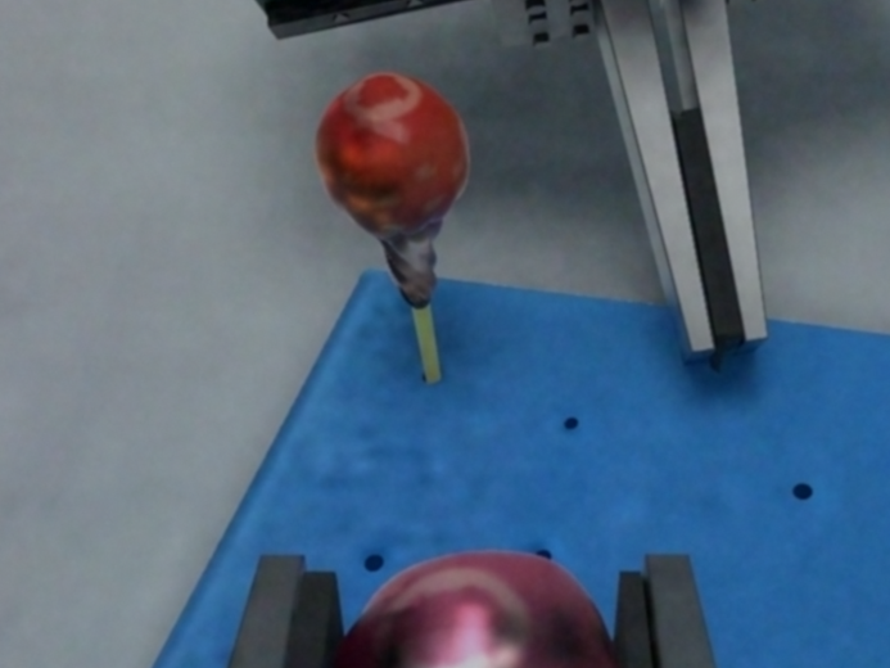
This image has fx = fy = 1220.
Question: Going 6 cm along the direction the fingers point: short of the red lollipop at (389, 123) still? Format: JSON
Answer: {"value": true}

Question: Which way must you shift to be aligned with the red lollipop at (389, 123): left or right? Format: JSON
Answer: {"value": "left"}

